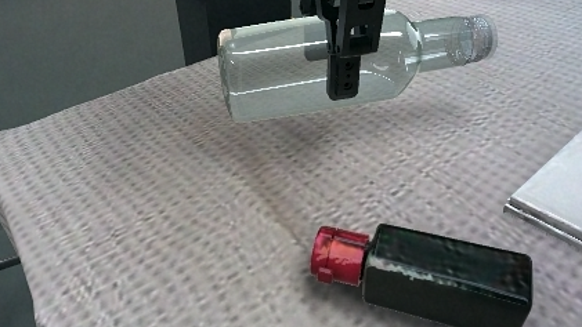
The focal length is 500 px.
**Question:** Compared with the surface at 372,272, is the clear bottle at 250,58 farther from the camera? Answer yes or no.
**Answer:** yes

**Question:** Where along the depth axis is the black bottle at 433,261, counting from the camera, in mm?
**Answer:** Relative to the camera, the black bottle at 433,261 sits at a depth of 266 mm.

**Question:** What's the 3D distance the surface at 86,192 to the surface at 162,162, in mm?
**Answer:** In the real scene, the surface at 86,192 and the surface at 162,162 are separated by 62 mm, point to point.

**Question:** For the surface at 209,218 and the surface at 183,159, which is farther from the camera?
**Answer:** Between the surface at 209,218 and the surface at 183,159, the one lying at greater depth is the surface at 183,159.

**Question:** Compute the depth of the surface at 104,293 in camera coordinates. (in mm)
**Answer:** The surface at 104,293 lies at roughly 291 mm from the camera.

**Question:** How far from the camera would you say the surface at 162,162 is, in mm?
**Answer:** The depth at the surface at 162,162 is 389 mm.

